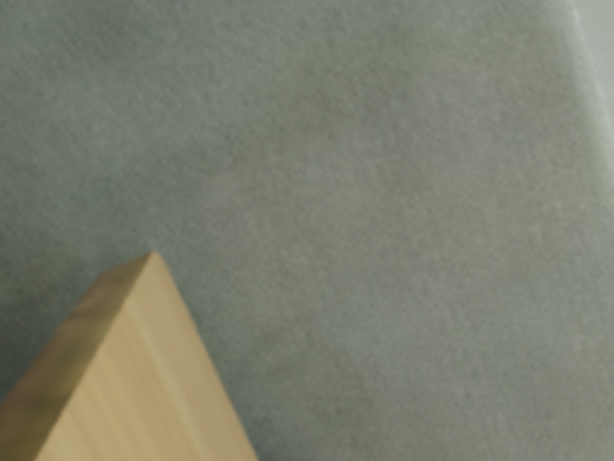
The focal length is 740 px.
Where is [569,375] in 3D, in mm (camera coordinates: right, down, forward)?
(197, 111, 590)

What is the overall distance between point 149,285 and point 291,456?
25.5 cm

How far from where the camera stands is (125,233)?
52.8 centimetres

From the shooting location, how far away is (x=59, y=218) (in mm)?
520

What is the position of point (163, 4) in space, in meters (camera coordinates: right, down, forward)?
(-0.099, -0.155, 0.501)

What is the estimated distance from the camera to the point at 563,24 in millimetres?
537

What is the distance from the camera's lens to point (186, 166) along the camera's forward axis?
1.719 ft

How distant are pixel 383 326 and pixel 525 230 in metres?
0.12

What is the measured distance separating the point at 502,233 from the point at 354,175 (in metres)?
0.12

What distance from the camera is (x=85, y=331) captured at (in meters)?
0.31

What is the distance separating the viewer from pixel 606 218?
56.9 cm

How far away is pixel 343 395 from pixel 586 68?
29.4 cm

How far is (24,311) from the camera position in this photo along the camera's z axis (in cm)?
52.9

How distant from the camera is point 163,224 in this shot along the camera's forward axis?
1.738 ft

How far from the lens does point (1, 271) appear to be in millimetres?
521

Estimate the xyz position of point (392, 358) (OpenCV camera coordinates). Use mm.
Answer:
(62, 97, 571)
